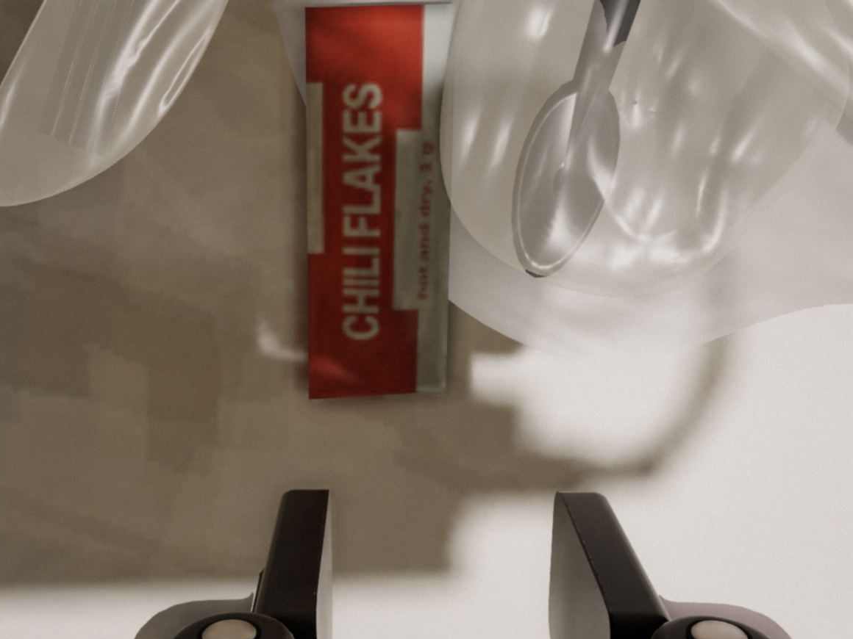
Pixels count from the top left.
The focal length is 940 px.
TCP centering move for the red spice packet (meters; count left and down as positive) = +0.01, -0.05
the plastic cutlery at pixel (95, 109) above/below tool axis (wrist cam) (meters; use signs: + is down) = -0.06
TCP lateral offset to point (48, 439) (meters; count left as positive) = +0.07
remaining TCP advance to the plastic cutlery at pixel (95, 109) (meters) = 0.03
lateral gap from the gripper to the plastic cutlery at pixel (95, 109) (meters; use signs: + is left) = +0.05
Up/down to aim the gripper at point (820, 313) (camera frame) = up
